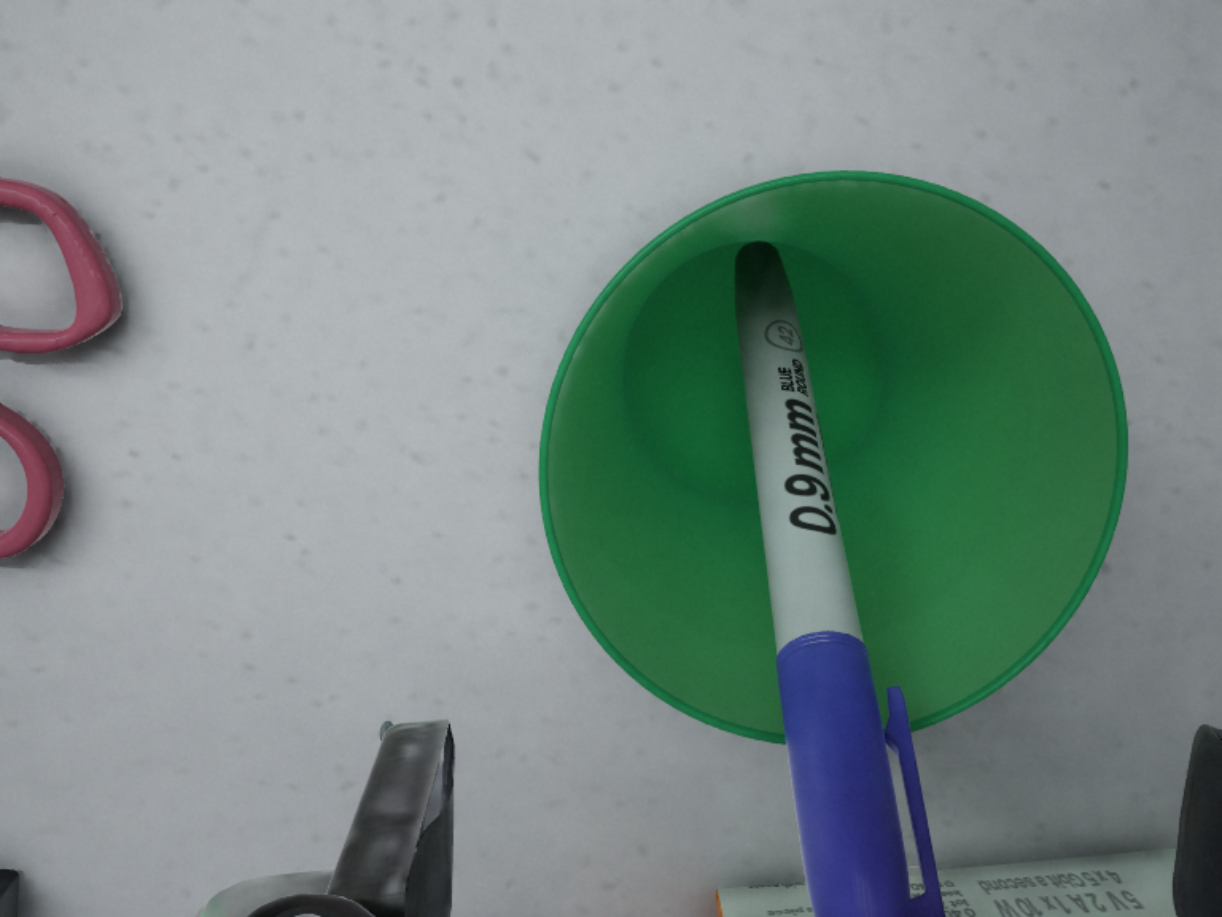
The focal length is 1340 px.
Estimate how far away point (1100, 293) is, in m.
0.25
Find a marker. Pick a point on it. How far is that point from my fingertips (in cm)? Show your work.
Where the fingertips would meet: at (801, 760), depth ~ 16.5 cm
Marker: at (783, 427), depth ~ 20.5 cm
Ahead = object depth - fingertip depth = 20.5 - 16.5 = 4.0 cm
Right of the fingertips ~ 0.3 cm
Down from the fingertips ~ -4.2 cm
Distance = sqrt(ahead**2 + right**2 + down**2) = sqrt(4.0**2 + 0.3**2 + (-4.2)**2) = 5.8 cm
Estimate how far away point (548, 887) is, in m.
0.28
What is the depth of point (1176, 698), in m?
0.27
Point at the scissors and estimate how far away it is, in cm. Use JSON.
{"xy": [91, 306], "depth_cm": 23.6}
